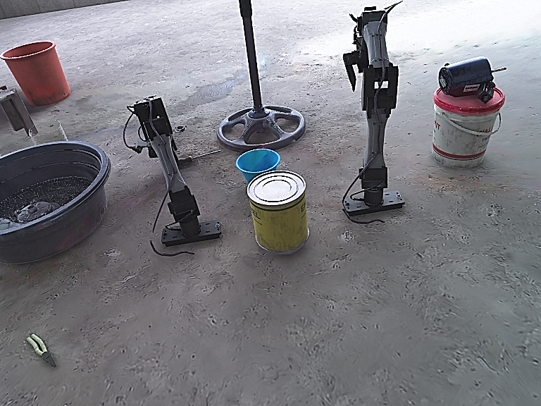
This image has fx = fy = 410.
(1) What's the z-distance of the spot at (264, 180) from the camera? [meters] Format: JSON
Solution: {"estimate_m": 1.23}
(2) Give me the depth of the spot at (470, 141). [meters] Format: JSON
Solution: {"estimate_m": 1.44}
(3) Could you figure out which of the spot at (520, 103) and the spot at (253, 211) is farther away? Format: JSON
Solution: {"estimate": "spot at (520, 103)"}
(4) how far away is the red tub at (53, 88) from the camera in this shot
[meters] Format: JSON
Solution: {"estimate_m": 2.47}
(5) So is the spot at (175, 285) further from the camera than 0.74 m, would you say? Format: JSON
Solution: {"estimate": true}
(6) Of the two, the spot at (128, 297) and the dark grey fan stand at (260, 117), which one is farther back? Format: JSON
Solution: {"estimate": "dark grey fan stand at (260, 117)"}
